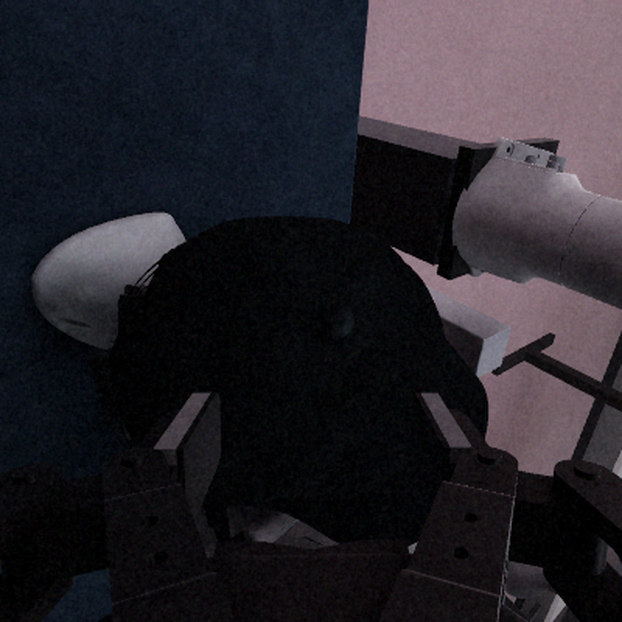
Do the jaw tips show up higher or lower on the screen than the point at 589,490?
Higher
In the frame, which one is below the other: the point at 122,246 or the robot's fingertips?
The robot's fingertips
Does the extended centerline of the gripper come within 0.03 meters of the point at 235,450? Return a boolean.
False
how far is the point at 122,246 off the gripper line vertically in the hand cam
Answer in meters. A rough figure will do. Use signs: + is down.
-0.03
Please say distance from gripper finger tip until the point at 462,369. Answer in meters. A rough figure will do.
0.25
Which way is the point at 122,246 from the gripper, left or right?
left
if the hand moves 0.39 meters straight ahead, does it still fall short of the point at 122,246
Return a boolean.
False
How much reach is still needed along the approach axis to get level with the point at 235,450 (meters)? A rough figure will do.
0.07
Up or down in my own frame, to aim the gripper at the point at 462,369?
down
